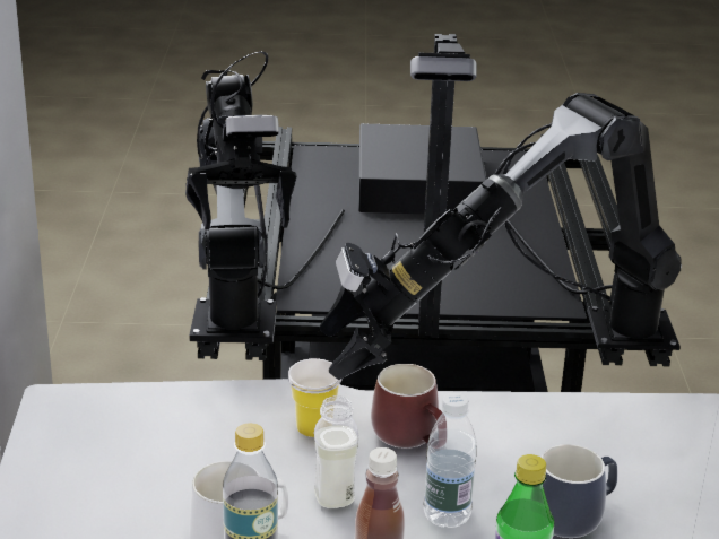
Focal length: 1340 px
**How far off is the milk bottle seen at (343, 427) from whoever took this picture, in metres? Answer in a sentence.**
The milk bottle seen at (343, 427) has a depth from the camera of 1.6 meters.

**Does the clear water bottle seen at (451, 507) sit beyond the 1 meter mark from the camera? (Y/N)**
Y

**What's the camera depth reading for the red mug seen at (396, 409), in metres? Answer in a sentence.**
From the lens, the red mug seen at (396, 409) is about 1.8 meters away.

**Guess how far the brown coffee bottle seen at (386, 515) is from the lens. In metres, please. Answer in a sentence.**
The depth of the brown coffee bottle seen at (386, 515) is 1.5 meters.

**quick check: the spot at pixel (190, 445) or the green soda bottle seen at (528, 498) closer to cam? Answer in a sentence.**
Between the spot at pixel (190, 445) and the green soda bottle seen at (528, 498), the one that comes first in depth is the green soda bottle seen at (528, 498).

